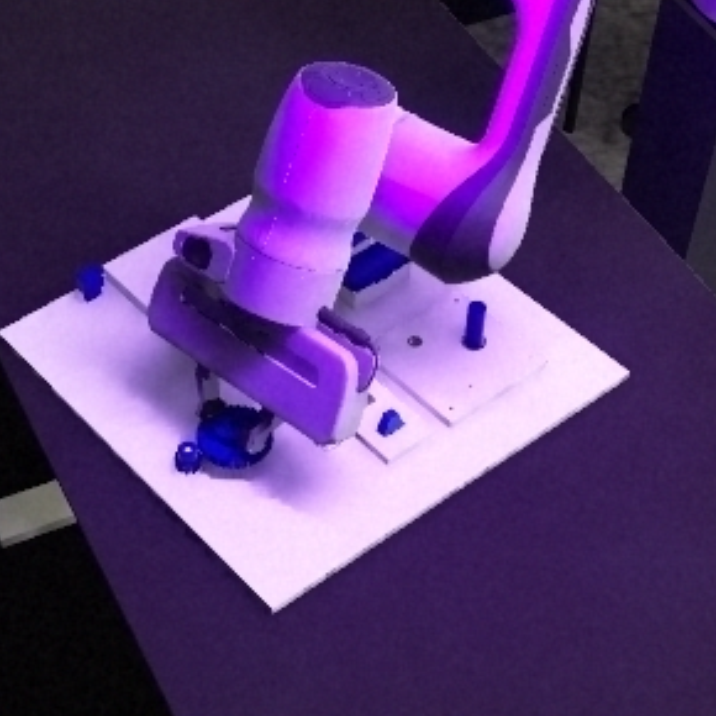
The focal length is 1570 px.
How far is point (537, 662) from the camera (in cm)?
114.9
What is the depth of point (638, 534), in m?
1.217
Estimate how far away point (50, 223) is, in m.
1.477
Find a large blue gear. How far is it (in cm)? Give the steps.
Location: (228, 428)
Edge pixels: (219, 414), (250, 466)
Apparent size = √((250 − 219)² + (466 − 414)²) = 61 px
True size ≈ 4.9 cm
Distance from the camera = focal length × true size ÷ apparent size = 1570 × 4.9 ÷ 61 = 126.1 cm
